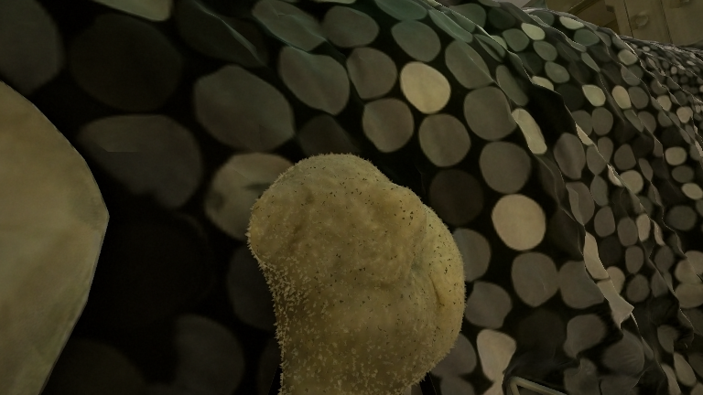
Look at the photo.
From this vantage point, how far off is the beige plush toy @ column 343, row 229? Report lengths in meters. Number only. 0.117
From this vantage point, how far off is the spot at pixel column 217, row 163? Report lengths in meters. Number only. 0.164
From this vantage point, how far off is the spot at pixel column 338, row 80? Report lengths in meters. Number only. 0.211
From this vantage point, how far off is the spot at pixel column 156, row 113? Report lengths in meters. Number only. 0.161
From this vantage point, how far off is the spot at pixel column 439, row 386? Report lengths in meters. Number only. 0.209
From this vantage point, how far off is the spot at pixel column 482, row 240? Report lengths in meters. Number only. 0.233
